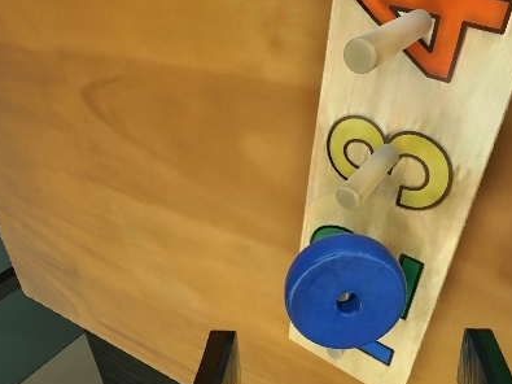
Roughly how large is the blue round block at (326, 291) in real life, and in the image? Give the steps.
Actual span: about 3.8 cm
Opposite edges: (283, 291), (407, 291)
Span in the image = 407 - 283 = 124 px
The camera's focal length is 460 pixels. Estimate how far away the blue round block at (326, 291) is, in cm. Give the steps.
Distance from the camera = focal length * actual span / span in the image = 460 * 3.8 / 124 = 14.1 cm
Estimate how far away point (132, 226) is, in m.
0.252
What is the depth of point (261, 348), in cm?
23.7
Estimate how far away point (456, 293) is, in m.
0.161
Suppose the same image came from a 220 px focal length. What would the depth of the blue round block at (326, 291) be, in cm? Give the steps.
Distance from the camera = focal length * actual span / span in the image = 220 * 3.8 / 124 = 6.7 cm
